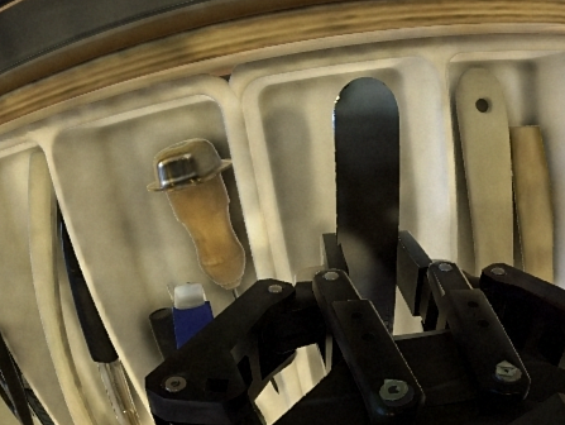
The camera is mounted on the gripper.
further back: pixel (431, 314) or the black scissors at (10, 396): the black scissors at (10, 396)
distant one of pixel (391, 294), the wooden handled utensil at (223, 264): the wooden handled utensil at (223, 264)
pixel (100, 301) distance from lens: 19.1 centimetres
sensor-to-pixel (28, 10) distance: 8.6 centimetres
